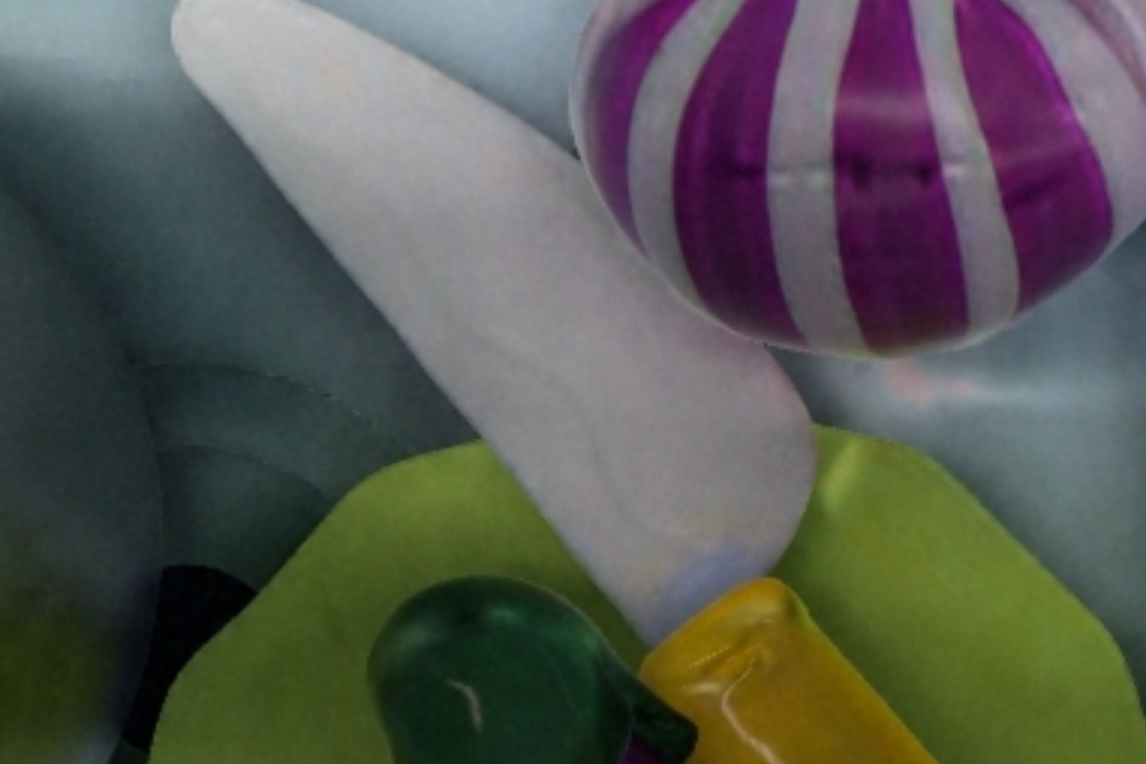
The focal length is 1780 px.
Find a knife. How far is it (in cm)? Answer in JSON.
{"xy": [657, 428], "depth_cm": 16.7}
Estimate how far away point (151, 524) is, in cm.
16.6
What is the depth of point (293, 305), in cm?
17.6
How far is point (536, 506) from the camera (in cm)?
16.6
